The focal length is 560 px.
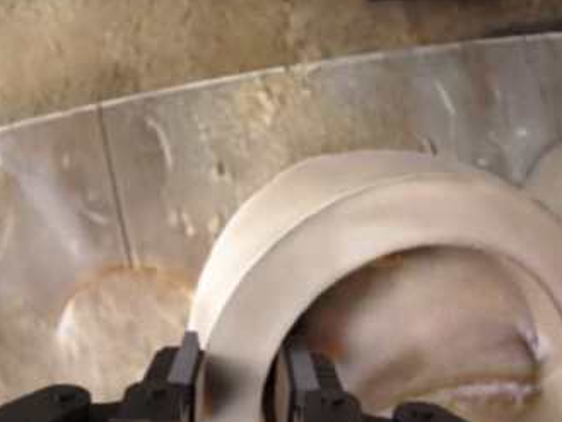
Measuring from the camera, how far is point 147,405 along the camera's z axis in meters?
0.102

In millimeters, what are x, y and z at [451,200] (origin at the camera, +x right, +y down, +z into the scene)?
(43, -3, 136)

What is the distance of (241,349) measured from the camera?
0.446 feet

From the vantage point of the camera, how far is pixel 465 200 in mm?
136

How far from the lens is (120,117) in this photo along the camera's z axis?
1.391ft

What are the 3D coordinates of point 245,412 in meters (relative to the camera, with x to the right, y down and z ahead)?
(-0.009, 0.052, 0.138)

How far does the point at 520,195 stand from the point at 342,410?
73mm

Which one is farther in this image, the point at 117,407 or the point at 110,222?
the point at 110,222

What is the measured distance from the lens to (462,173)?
13.7cm

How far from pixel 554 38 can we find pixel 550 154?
10.0cm

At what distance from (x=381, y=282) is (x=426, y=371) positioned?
3.2 cm

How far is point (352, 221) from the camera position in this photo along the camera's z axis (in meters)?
0.135

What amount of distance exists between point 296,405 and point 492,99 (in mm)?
376

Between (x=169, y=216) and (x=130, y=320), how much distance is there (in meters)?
0.094

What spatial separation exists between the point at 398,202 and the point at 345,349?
48mm

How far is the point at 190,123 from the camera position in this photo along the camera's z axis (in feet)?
1.396

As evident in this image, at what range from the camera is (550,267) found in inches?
5.48

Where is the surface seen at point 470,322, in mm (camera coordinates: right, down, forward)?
(57, 33, 159)

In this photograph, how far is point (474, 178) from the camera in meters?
0.136
